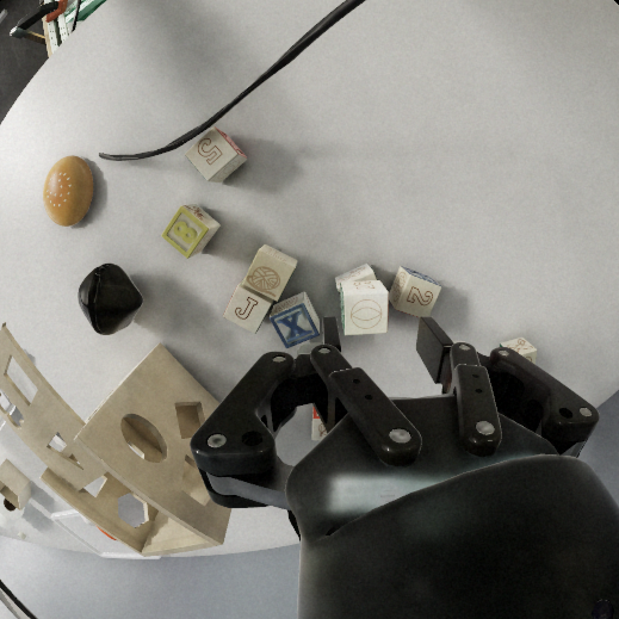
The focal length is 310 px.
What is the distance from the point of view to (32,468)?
0.408m

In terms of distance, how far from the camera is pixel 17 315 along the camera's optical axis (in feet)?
0.908

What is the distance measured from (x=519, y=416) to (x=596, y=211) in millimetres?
294

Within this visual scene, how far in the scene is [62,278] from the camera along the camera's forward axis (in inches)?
10.19

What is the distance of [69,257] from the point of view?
25.1 cm

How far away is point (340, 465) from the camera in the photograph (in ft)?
0.230

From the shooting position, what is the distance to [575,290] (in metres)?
0.249

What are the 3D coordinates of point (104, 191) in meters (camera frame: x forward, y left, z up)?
(0.228, 0.192, 0.113)

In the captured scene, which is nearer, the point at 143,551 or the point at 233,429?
the point at 233,429

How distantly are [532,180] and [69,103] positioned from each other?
457mm

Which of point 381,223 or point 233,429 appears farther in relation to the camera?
point 381,223

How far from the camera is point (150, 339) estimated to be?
0.281 meters

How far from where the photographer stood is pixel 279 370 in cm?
11.0

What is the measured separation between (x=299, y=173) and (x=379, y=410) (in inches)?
7.89

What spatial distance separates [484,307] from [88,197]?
1.277 ft

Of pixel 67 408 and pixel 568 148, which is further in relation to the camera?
pixel 568 148

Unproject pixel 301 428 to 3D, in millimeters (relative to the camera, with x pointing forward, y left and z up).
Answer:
(314, 9, -129)

